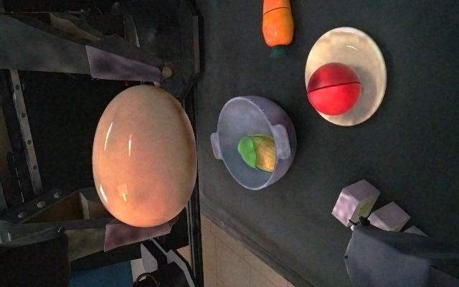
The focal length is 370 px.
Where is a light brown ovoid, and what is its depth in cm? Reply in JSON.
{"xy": [131, 146], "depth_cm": 13.4}
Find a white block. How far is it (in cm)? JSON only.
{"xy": [350, 202], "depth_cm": 37.1}
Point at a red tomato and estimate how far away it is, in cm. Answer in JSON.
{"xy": [342, 102], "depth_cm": 35.0}
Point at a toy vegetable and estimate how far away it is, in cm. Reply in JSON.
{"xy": [247, 152], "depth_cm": 47.5}
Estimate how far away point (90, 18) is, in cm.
54.7
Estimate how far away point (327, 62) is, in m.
0.398
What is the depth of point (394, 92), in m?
0.347
